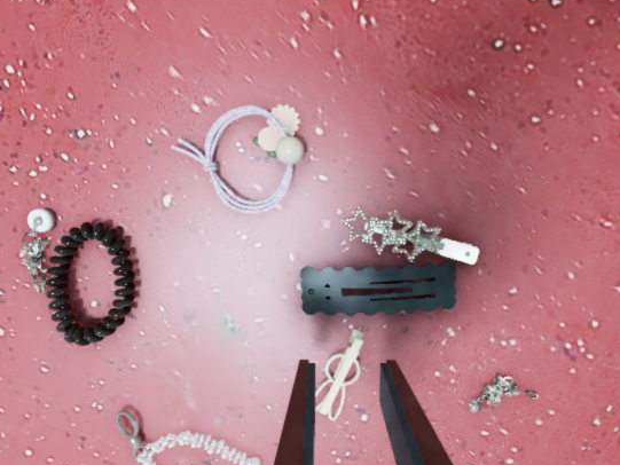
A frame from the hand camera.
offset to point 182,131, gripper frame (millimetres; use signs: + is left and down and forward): (+86, -119, +35)
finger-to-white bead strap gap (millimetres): 110
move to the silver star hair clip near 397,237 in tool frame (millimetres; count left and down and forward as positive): (-28, -62, +29)
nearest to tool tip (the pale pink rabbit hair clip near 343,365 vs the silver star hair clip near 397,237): pale pink rabbit hair clip
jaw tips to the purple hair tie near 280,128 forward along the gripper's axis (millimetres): 26
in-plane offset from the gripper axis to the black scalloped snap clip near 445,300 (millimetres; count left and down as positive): (-56, -26)
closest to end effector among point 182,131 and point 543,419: point 543,419
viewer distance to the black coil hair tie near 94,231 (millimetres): 157
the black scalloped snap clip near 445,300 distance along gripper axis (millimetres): 32
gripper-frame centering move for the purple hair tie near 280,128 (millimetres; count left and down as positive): (+33, -118)
